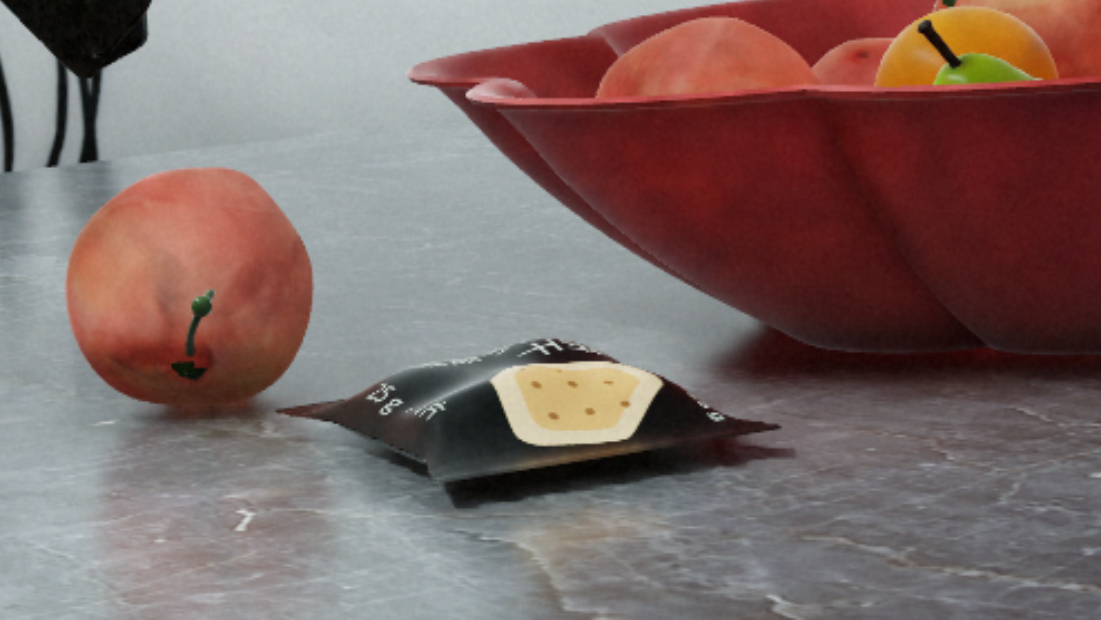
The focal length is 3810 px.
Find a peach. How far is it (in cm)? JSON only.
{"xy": [170, 270], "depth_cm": 64.2}
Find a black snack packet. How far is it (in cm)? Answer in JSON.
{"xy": [478, 395], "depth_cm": 57.4}
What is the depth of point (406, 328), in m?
0.728
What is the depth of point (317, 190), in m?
0.984
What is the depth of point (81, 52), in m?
0.702
